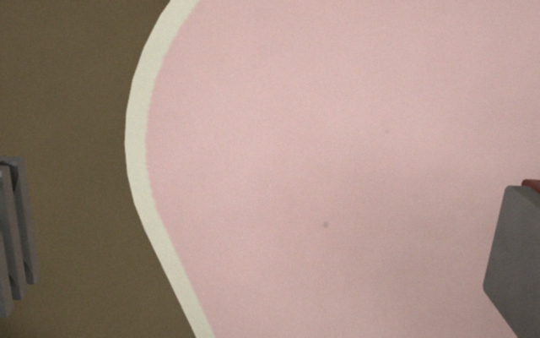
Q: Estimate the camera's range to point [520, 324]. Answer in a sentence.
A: It's roughly 2.5 inches from the lens.
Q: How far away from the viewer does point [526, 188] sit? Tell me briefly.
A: Roughly 2.7 inches.
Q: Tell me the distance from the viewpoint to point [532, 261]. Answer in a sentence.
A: That's 2.4 inches.
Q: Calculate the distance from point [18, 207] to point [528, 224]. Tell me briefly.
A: About 2.8 inches, straight-line.
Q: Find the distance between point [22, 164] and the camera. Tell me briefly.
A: Approximately 2.6 inches.
